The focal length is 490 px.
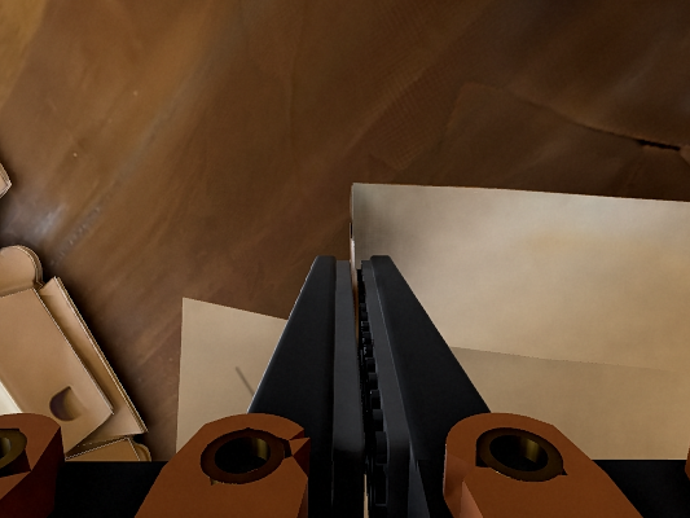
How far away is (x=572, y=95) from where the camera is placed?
15.8 centimetres

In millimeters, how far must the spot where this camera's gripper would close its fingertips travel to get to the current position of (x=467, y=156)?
88

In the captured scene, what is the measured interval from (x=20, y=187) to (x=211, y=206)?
9.0cm

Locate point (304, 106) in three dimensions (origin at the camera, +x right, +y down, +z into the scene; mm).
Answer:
(-15, -55, 176)

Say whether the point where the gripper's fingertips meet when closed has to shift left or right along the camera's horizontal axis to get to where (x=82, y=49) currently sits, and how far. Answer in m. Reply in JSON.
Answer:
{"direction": "left", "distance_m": 0.103}

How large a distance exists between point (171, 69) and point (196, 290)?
0.088 meters

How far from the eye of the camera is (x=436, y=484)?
3.9 centimetres

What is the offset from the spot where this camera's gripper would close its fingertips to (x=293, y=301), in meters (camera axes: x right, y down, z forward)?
(-0.023, 0.007, 0.092)

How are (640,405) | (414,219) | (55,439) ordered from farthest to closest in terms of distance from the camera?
1. (640,405)
2. (414,219)
3. (55,439)

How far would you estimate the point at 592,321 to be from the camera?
0.133 meters

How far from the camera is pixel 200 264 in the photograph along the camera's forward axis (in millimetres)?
202

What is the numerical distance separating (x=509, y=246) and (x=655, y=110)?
8.0cm

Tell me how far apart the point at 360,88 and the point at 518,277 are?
88 mm

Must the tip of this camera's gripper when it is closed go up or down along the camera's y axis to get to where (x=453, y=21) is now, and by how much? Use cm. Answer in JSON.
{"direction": "up", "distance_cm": 8.7}

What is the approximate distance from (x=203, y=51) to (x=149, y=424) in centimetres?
16.8

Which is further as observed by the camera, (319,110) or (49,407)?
(49,407)

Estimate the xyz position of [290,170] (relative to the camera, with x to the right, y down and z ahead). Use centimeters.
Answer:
(-2.1, -3.3, 18.4)

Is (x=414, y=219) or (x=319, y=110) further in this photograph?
(x=319, y=110)

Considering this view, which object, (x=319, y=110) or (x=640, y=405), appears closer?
(x=640, y=405)

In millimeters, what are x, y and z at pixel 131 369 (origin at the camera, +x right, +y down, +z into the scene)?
(-99, 51, 225)

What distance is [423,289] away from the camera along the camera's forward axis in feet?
0.406

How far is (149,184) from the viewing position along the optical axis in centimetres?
19.7

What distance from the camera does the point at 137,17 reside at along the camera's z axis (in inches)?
7.08

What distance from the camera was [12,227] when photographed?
8.54 inches

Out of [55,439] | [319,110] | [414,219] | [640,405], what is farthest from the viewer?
[319,110]

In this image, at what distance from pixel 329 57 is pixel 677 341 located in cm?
13.9

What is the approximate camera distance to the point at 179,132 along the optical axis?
0.189 meters
